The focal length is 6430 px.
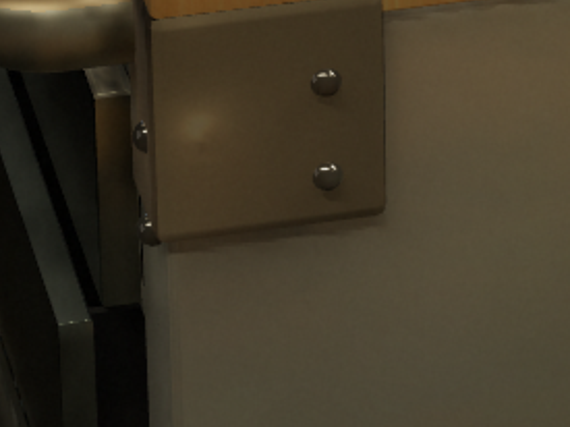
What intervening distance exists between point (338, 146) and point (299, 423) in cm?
10.8

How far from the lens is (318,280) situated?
81.77 inches

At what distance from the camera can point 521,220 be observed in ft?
6.829

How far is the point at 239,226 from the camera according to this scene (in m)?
2.056

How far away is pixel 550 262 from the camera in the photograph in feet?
6.864

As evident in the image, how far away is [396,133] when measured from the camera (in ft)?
6.739

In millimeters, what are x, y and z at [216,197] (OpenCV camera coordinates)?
(-22, -5, 2048)

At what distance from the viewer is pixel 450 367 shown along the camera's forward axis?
6.909 feet

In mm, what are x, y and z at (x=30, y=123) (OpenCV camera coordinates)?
(-93, -33, 2354)

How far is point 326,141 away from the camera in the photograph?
2.046m

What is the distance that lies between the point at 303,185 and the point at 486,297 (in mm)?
81

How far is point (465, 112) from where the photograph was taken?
2.055m

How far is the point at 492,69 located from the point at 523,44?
0.50 inches

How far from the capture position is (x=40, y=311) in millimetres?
2151

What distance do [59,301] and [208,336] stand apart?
0.221ft

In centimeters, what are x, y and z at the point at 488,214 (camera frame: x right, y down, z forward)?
(6.6, 0.0, 207.7)
